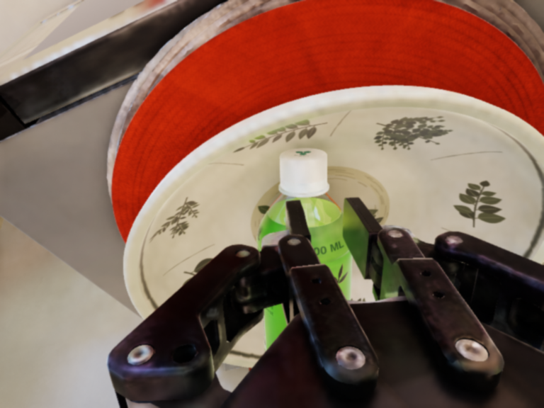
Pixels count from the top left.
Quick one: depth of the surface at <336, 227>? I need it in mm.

223 mm

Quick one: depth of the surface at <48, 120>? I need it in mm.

254 mm

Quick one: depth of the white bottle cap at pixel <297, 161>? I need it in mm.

212 mm

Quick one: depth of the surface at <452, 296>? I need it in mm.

90 mm

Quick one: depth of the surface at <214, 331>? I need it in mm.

107 mm

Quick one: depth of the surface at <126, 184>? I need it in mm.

277 mm

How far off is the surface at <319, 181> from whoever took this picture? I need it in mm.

219 mm

